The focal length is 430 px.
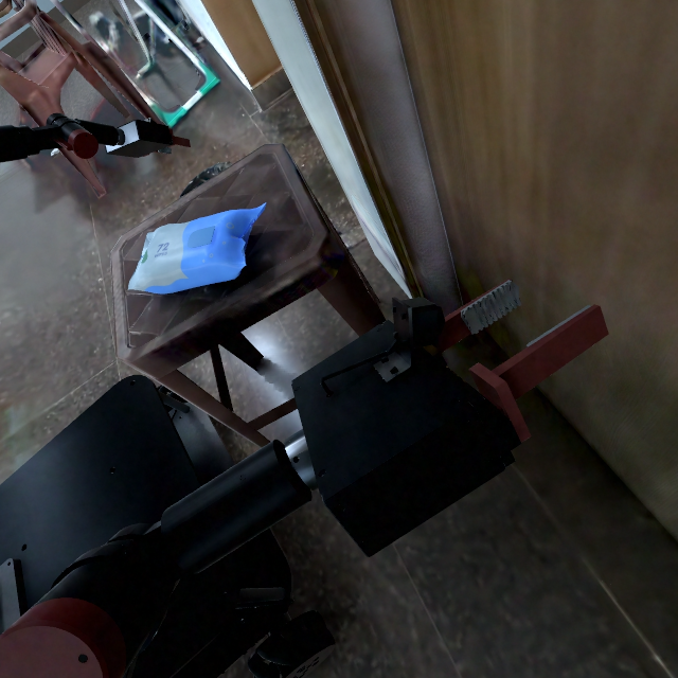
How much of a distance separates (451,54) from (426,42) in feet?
0.17

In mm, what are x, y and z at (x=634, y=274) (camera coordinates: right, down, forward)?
(275, -59, 397)

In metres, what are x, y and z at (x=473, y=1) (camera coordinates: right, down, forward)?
(0.117, -0.293, 0.381)

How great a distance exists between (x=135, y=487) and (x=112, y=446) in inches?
4.61

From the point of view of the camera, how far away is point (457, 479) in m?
0.20

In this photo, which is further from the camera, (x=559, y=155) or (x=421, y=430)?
(x=559, y=155)

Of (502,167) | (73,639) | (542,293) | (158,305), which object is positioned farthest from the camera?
(158,305)

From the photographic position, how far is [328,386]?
0.28m

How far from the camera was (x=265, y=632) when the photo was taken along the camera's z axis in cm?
72.8

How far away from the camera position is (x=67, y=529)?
2.556ft

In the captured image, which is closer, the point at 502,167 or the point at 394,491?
the point at 394,491

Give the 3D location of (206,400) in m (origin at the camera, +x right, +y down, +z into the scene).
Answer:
(-0.228, 0.108, 0.728)

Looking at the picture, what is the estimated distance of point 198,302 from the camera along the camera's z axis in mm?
615

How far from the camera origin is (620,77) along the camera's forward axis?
29.2cm

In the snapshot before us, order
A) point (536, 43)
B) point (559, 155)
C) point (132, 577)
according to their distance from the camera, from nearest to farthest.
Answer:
point (132, 577), point (536, 43), point (559, 155)

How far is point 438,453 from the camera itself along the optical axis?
7.63 inches

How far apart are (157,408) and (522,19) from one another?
80.6 cm

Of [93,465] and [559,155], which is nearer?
[559,155]

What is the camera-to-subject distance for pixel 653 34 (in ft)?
0.84

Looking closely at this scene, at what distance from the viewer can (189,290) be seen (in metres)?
0.64

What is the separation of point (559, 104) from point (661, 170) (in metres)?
0.10

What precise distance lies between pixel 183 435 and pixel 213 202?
0.56 m

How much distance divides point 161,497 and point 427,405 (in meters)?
0.68
